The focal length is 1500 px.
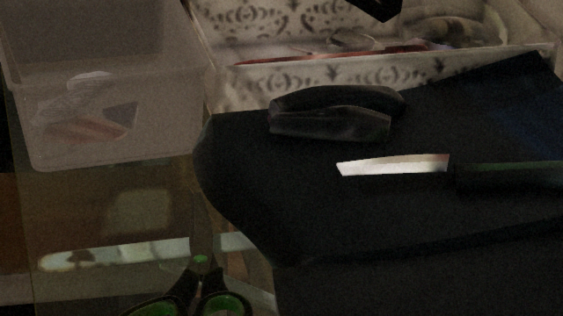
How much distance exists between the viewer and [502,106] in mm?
1048

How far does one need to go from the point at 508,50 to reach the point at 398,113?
0.116 meters

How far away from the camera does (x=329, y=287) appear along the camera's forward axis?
2.746ft

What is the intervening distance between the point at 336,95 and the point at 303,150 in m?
0.047

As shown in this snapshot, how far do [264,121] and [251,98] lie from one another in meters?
0.053

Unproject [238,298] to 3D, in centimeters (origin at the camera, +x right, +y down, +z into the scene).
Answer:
(-2.4, 7.8, 83.7)

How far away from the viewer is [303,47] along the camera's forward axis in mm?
1210

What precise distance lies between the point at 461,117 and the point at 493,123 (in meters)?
0.023

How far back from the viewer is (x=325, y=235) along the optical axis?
34.75 inches

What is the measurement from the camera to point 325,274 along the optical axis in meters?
0.852

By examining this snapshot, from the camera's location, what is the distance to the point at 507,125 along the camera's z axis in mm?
1023

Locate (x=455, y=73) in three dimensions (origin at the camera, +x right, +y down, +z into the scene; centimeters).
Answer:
(12.6, -6.1, 108.6)

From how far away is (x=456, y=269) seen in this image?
86.3 cm

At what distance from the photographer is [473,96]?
1.062 metres

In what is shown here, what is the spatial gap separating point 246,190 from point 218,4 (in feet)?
0.984

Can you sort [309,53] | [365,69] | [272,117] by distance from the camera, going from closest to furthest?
[272,117]
[365,69]
[309,53]

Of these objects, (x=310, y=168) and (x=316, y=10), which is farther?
(x=316, y=10)

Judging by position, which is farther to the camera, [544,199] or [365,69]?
[365,69]

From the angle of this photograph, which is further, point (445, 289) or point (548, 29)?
point (548, 29)

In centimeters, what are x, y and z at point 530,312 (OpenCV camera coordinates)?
(13.7, 8.5, 82.5)

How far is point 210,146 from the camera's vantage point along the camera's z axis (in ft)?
3.265

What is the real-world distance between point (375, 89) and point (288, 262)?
179mm

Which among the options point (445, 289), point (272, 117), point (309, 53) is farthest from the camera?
point (309, 53)
